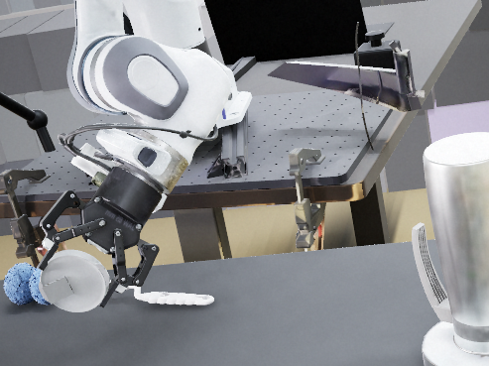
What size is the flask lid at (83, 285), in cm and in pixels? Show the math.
True size ≈ 8.3 cm
Edge pixels: (45, 267), (105, 296)
Size in the image = √((105 − 45)² + (296 − 267)²) = 67 px
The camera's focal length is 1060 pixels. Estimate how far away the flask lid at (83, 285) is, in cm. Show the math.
Depth = focal length × true size ÷ size in the image = 1060 × 8.3 ÷ 67 = 131.3 cm
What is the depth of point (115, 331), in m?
1.45
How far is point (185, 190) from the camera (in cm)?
165.2
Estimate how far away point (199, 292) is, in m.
1.52
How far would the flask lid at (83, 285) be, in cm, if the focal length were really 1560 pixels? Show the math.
Depth = focal length × true size ÷ size in the image = 1560 × 8.3 ÷ 67 = 193.3 cm
